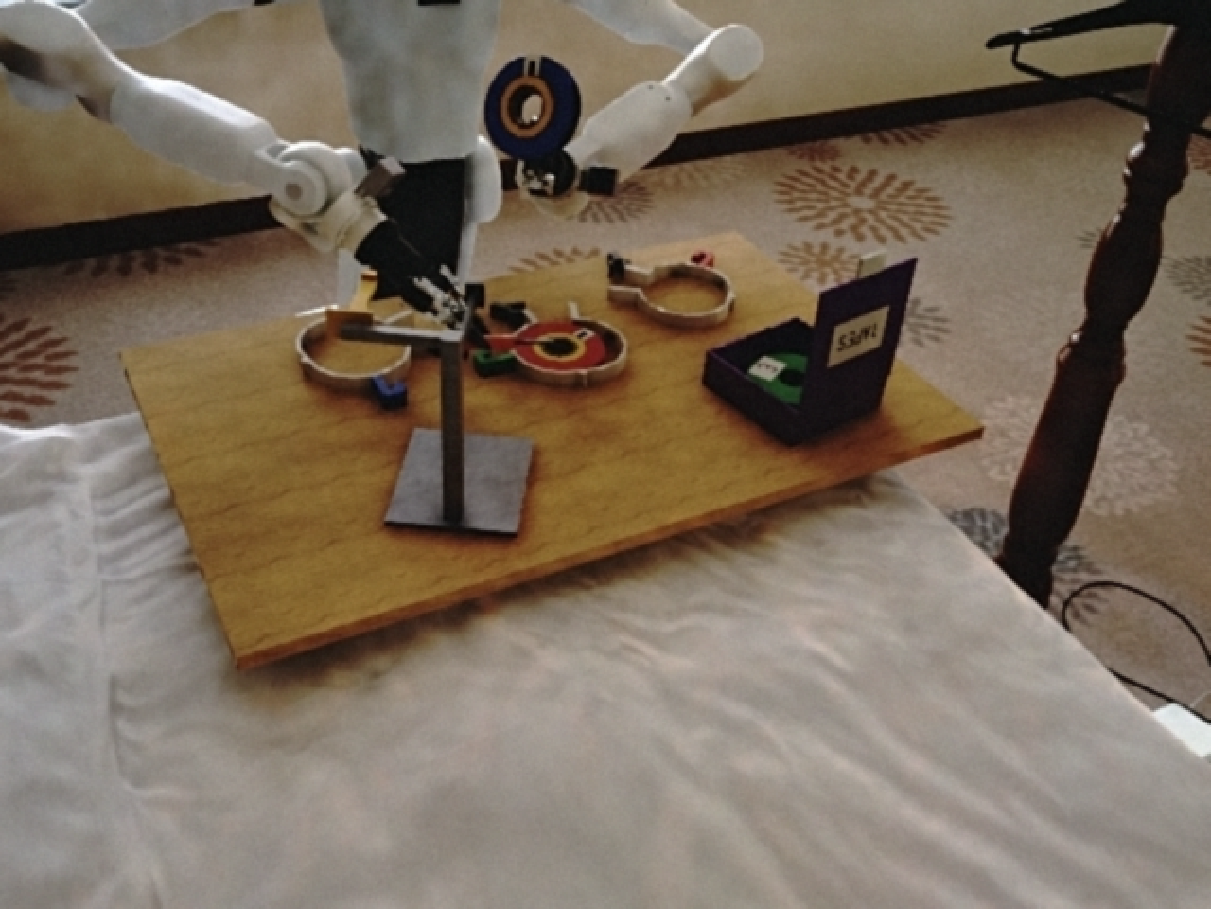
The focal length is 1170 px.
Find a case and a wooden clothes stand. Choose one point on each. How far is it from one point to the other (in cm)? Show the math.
Case: at (856, 364), depth ≈ 149.0 cm
Wooden clothes stand: at (1056, 476), depth ≈ 153.6 cm
Gap in the image plane ≈ 30.8 cm
Depth gap = 153.6 - 149.0 = 4.6 cm
Total distance = sqrt(gap in the image plane^2 + depth gap^2) = sqrt(30.8^2 + 4.6^2) = 31.1 cm
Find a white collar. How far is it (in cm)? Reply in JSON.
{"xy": [615, 264], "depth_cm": 183.0}
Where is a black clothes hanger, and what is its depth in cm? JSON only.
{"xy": [1194, 12], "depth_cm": 120.4}
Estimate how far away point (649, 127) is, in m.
1.757
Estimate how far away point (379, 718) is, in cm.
119.8
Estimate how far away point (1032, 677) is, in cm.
130.8
